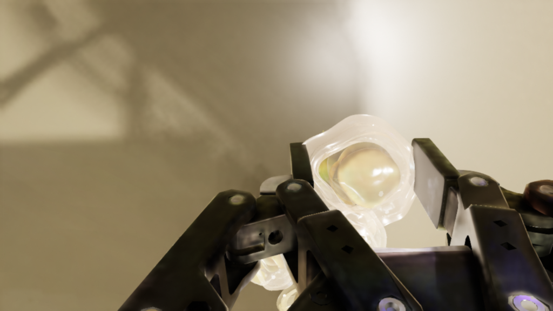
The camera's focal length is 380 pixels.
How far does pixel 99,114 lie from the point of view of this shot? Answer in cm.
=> 22.6 centimetres
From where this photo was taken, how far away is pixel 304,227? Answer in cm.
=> 10.1 centimetres
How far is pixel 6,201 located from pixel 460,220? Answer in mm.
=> 240 millimetres
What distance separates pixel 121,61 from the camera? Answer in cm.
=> 22.3 centimetres
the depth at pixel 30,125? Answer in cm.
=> 22.1 centimetres
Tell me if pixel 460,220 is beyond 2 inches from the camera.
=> yes
